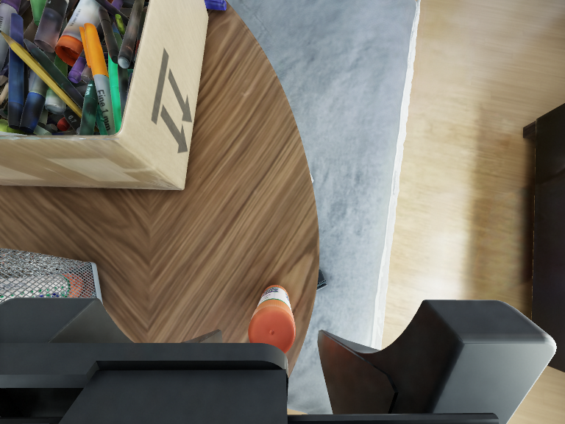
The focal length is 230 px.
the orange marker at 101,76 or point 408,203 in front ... The orange marker at 101,76
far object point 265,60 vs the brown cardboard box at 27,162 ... Point 265,60
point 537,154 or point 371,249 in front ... Point 371,249
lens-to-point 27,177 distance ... 21.8 centimetres
